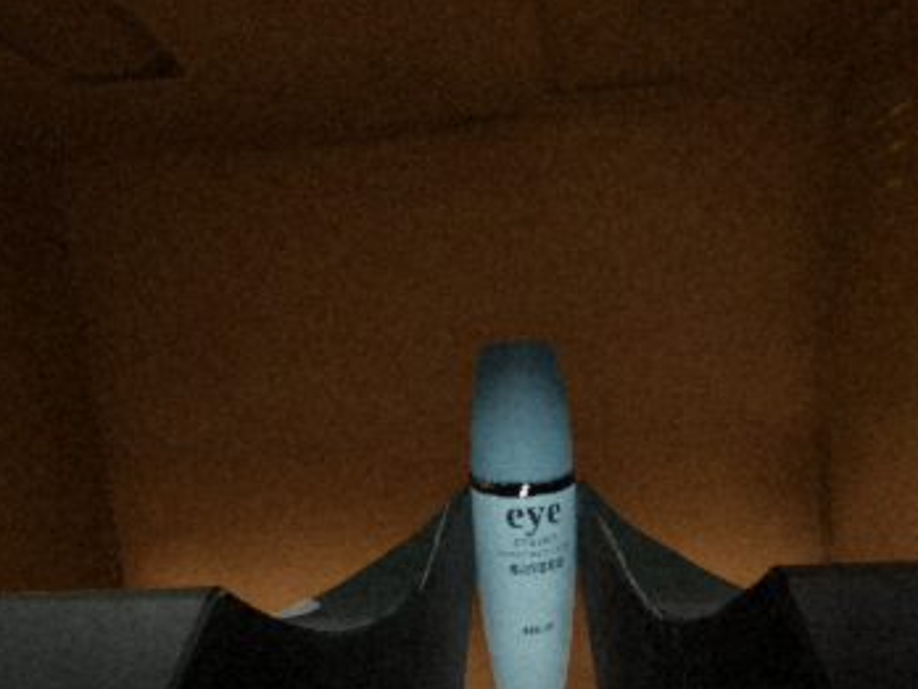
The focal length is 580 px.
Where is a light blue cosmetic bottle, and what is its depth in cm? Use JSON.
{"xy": [536, 679], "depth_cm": 13.6}
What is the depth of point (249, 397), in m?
0.159
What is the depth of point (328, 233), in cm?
15.4
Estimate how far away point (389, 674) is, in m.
0.069
